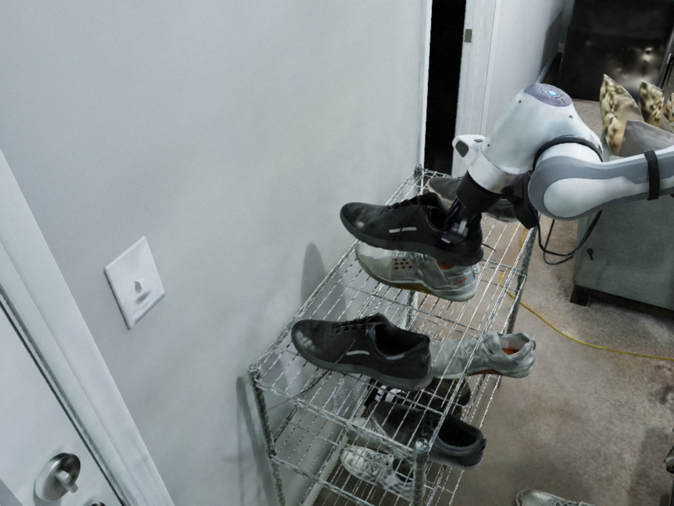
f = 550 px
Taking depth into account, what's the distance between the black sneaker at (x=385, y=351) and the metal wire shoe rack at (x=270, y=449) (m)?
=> 0.41 m
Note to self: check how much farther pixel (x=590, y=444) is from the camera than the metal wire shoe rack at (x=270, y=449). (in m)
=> 0.61 m
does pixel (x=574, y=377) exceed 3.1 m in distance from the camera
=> Nope
